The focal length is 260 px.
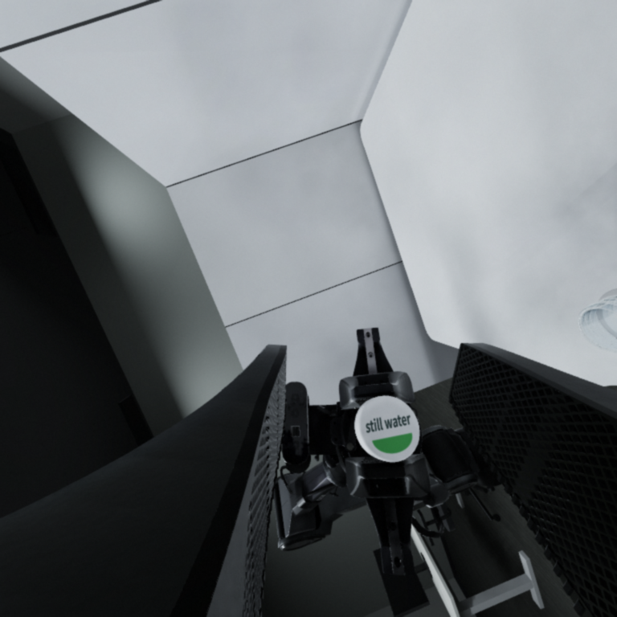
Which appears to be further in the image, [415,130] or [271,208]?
[271,208]

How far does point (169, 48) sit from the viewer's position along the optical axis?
1.156 feet

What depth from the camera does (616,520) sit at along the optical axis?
41 millimetres

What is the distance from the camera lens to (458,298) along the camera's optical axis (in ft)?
1.800

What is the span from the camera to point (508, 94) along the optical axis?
31.1 centimetres

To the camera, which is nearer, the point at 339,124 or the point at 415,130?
the point at 415,130

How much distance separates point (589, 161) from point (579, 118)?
4.1 cm

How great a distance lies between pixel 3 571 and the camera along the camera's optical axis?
0.018 meters

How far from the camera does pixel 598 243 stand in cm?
27.8

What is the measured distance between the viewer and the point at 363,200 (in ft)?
2.457

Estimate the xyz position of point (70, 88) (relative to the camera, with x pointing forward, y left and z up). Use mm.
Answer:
(357, 321, 296)

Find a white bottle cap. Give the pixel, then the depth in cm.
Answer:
(377, 421), 13.4 cm

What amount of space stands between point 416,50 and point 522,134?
0.244m

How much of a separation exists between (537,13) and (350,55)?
31.7cm

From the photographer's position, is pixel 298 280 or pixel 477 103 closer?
pixel 477 103

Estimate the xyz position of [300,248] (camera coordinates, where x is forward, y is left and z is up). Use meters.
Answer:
(0.749, 0.022, 0.169)

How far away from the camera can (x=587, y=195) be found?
272 mm

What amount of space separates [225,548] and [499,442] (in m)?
0.071
